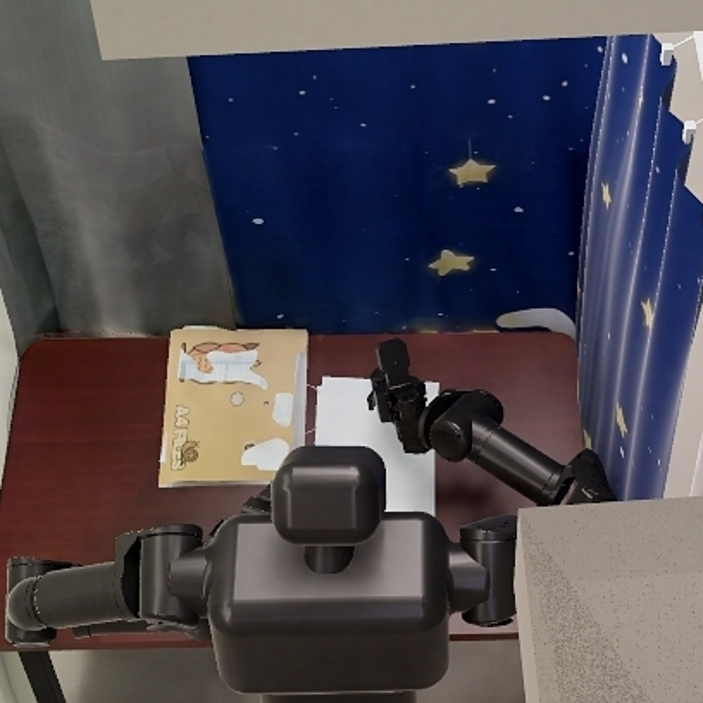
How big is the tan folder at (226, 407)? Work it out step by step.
Actual span ≈ 24.1 cm
Edges: (165, 407), (304, 409)
Span in the image = √((304 − 165)² + (409 − 407)²) = 139 px
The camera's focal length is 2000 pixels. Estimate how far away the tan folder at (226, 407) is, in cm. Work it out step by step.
Depth = focal length × actual span ÷ span in the image = 2000 × 24.1 ÷ 139 = 346.8 cm
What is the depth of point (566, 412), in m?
3.508
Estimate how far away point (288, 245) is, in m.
3.378
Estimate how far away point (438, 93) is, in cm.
308.7
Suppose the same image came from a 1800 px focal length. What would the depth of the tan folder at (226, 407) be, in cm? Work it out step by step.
Depth = focal length × actual span ÷ span in the image = 1800 × 24.1 ÷ 139 = 312.1 cm
